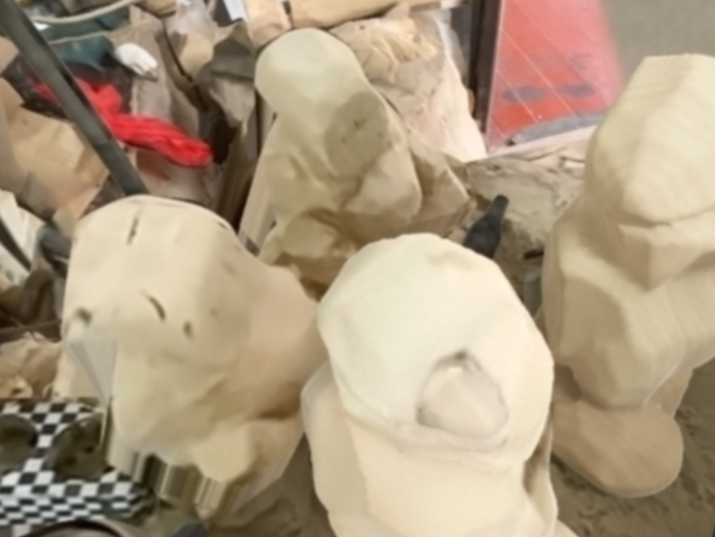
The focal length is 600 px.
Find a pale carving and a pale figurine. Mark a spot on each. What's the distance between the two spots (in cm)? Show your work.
Pale carving: at (180, 286), depth ≈ 23.5 cm
Pale figurine: at (427, 314), depth ≈ 13.4 cm
Offset in the image plane ≈ 9.7 cm
Depth offset = 23.5 - 13.4 = 10.1 cm
Distance = sqrt(offset in the image plane^2 + depth offset^2) = sqrt(9.7^2 + 10.1^2) = 14.0 cm
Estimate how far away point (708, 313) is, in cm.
22.4
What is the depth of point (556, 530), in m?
0.240
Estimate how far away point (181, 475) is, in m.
0.257
